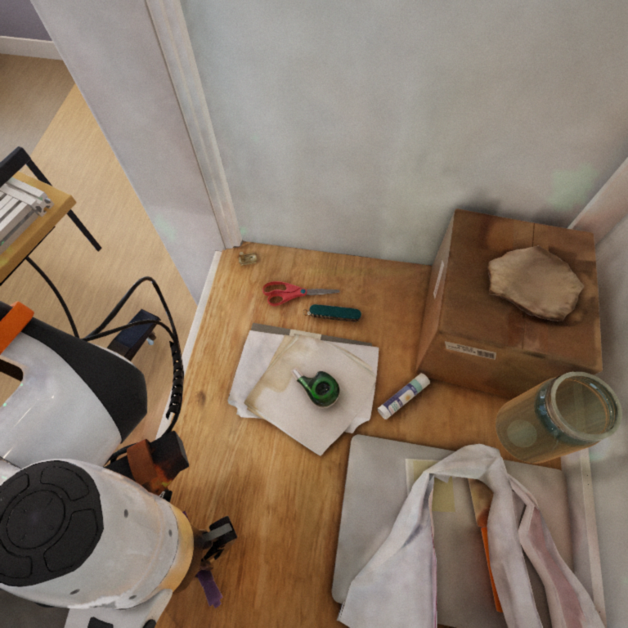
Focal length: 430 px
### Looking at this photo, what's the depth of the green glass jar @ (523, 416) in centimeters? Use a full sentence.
From the viewpoint of this photo, the green glass jar @ (523, 416) is 57.3 cm away.

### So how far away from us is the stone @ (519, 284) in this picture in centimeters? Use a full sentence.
Measured from the camera, the stone @ (519, 284) is 57.1 cm away.

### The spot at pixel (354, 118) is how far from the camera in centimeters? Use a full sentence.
The spot at pixel (354, 118) is at a depth of 53.7 cm.

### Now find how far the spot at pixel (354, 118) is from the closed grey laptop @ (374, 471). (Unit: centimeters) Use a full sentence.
The estimated distance from the spot at pixel (354, 118) to the closed grey laptop @ (374, 471) is 48.6 cm.

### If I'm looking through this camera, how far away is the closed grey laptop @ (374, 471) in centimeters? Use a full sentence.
The closed grey laptop @ (374, 471) lies at roughly 62.5 cm from the camera.

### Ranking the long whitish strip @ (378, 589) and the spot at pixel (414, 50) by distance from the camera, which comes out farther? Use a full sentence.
Between the long whitish strip @ (378, 589) and the spot at pixel (414, 50), the greater distance from the camera belongs to the long whitish strip @ (378, 589).

